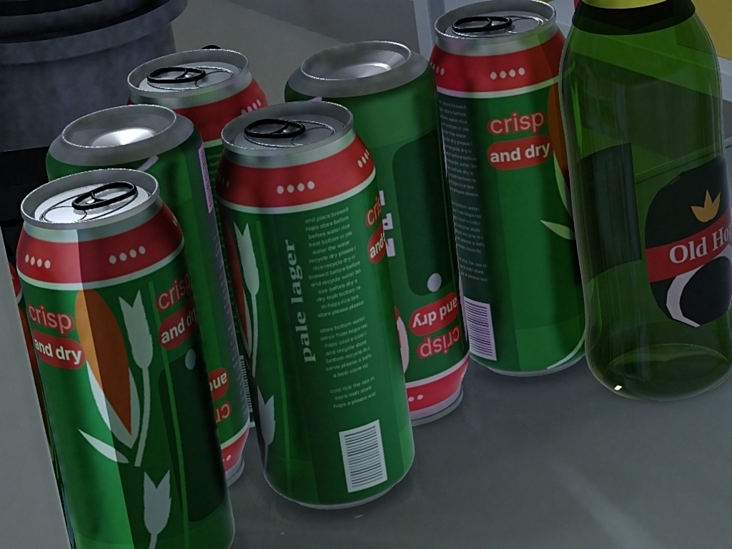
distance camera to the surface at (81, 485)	0.967 m
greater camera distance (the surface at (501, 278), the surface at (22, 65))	the surface at (22, 65)
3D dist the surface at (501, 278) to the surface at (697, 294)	0.091 m
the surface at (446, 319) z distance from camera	1.076 m
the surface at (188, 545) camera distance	0.975 m
